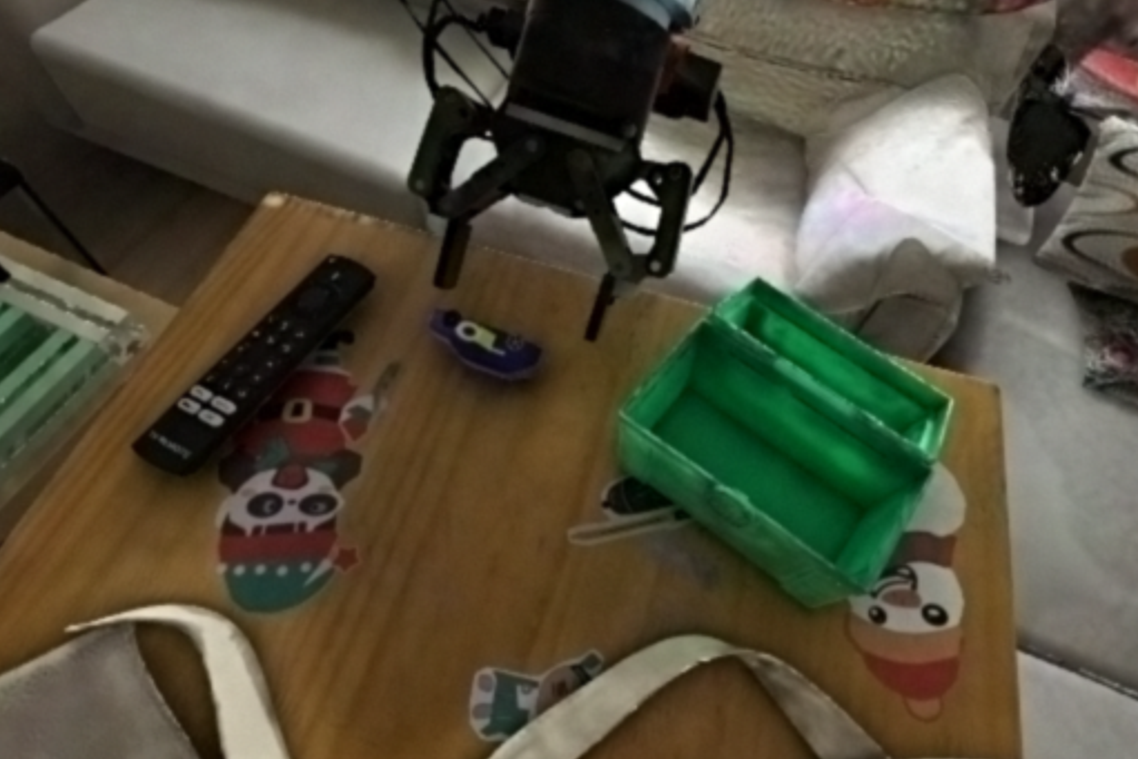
From this photo, how wide is the green box located at x=749, y=381 (m)?
Approx. 0.143 m.
How far is the green box located at x=749, y=381 from me, looking through this camera (m)?
Approx. 0.355 m.
The toy car located at x=506, y=348 and the white pillow located at x=938, y=134: which of them is farther from the lens?
The white pillow.
